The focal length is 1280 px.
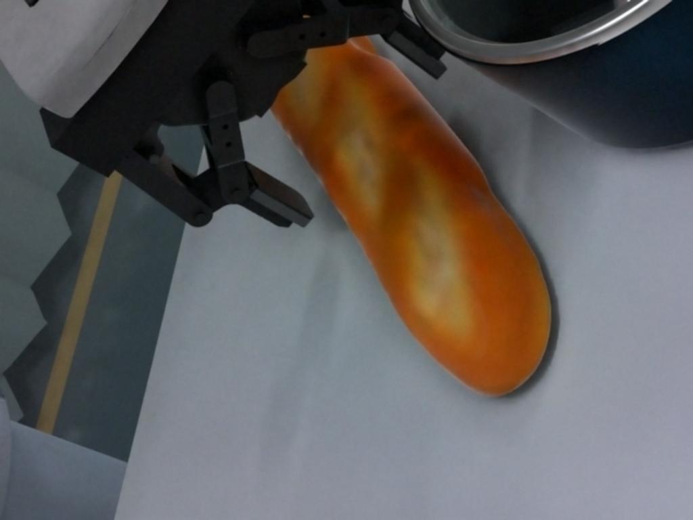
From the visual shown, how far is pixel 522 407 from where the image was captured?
48.9 cm

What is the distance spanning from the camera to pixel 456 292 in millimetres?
496

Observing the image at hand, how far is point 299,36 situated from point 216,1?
95mm

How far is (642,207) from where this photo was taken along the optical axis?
0.487 metres

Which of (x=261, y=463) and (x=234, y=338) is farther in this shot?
(x=234, y=338)

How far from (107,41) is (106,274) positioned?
1.865m

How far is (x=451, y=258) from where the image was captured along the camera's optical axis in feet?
1.654

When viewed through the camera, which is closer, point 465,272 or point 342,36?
point 465,272

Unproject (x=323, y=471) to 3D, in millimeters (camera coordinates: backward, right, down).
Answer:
(-552, -10, 91)

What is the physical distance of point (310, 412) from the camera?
0.573 m

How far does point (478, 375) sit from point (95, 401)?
1698 millimetres

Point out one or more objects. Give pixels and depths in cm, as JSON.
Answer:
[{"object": "orange baguette", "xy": [371, 178], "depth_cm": 55.2}]

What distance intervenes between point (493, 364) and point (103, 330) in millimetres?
1762

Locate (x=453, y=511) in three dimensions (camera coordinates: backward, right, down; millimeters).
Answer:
(-493, 41, 97)

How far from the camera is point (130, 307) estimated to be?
2147mm

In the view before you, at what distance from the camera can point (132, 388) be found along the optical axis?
6.711ft

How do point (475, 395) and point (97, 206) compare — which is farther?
point (97, 206)

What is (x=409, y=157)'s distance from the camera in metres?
0.543
